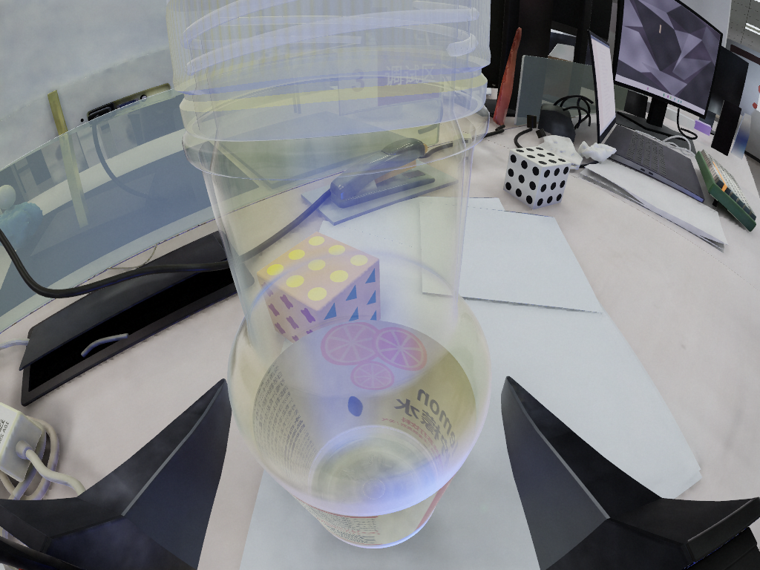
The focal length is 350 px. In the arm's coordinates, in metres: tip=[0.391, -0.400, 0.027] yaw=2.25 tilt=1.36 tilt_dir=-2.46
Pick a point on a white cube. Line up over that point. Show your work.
White cube: at (532, 167)
Going straight down, the gripper lands at: (375, 472)
Gap right in the picture: about 0.183 m
Gap up in the picture: about 0.305 m
Picture right, in the arm's axes = (cos(yaw), sin(yaw)) = (cos(2.25), sin(2.25)) = (-0.628, 0.778)
Picture up, in the arm's axes = (-sin(yaw), cos(yaw)) = (-0.778, -0.628)
Move = gap right * picture right + gap up * picture up = 0.183 * (-0.628, 0.778) + 0.305 * (-0.778, -0.628) = (-0.352, -0.049) m
Target = tip + move = (0.391, -0.400) + (-0.352, -0.049) = (0.039, -0.449) m
Length of the move = sqrt((-0.352)^2 + (-0.049)^2) = 0.355 m
Lined up before the move (within 0.02 m)? 0.355 >= 0.02, so no
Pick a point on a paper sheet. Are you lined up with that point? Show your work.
Paper sheet: at (496, 260)
Going straight down, the gripper lands at: (375, 472)
Gap right in the picture: about 0.110 m
Gap up in the picture: about 0.187 m
Picture right, in the arm's axes = (cos(yaw), sin(yaw)) = (cos(2.25), sin(2.25)) = (-0.628, 0.778)
Picture up, in the arm's axes = (-sin(yaw), cos(yaw)) = (-0.778, -0.628)
Move = gap right * picture right + gap up * picture up = 0.110 * (-0.628, 0.778) + 0.187 * (-0.778, -0.628) = (-0.215, -0.032) m
Target = tip + move = (0.391, -0.400) + (-0.215, -0.032) = (0.176, -0.432) m
Length of the move = sqrt((-0.215)^2 + (-0.032)^2) = 0.217 m
Lined up (within 0.02 m)? 0.217 >= 0.02, so no
